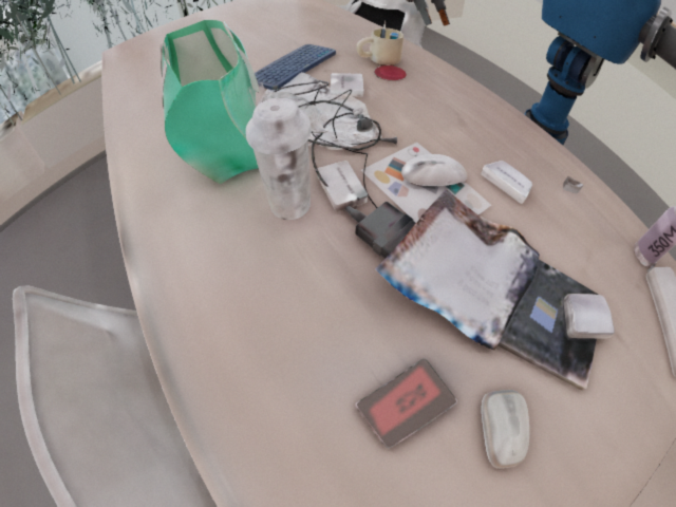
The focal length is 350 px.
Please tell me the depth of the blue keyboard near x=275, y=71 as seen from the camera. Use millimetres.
860 mm

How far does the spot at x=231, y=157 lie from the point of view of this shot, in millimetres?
613 mm

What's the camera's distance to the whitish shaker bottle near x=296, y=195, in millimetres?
549 mm

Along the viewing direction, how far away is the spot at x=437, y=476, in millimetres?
383 mm

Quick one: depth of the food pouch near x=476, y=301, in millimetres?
489 mm

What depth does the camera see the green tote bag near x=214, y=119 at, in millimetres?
505 mm

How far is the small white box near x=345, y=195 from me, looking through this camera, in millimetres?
604 mm

